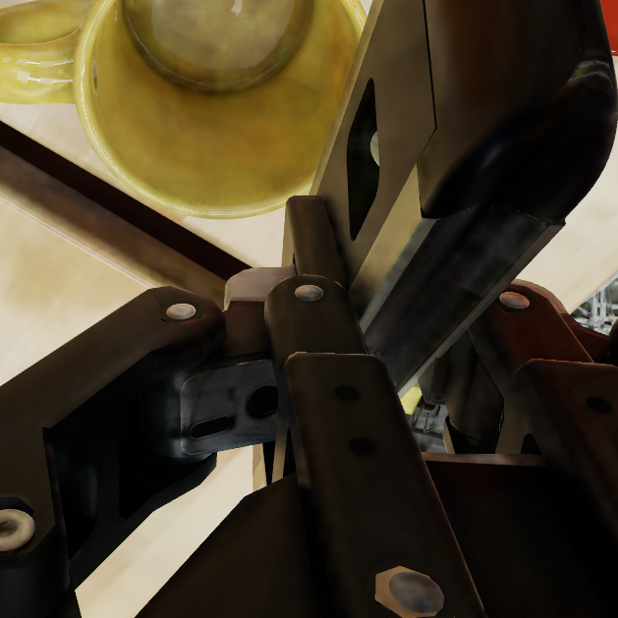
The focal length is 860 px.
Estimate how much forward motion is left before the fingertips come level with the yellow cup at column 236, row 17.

Approximately 18.7 centimetres.

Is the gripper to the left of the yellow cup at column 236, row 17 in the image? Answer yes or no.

No

